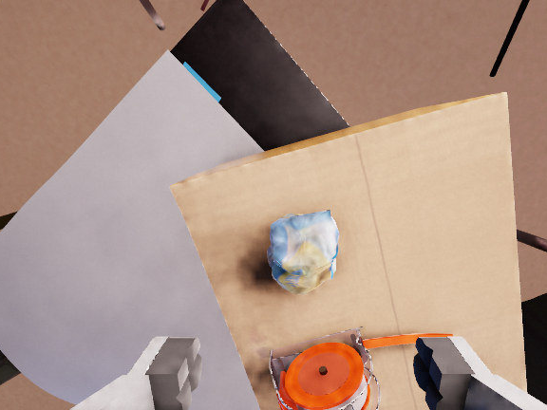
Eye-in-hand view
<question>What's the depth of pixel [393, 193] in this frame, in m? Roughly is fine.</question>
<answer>0.18 m</answer>
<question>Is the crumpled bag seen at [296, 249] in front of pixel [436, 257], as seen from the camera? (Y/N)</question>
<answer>Y</answer>
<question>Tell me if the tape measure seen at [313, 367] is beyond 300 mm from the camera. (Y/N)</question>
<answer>N</answer>
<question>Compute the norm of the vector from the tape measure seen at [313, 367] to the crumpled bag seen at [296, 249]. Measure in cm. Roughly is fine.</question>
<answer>10 cm</answer>
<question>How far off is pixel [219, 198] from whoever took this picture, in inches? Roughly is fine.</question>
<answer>7 in</answer>
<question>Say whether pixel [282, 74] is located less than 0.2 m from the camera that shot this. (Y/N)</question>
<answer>N</answer>
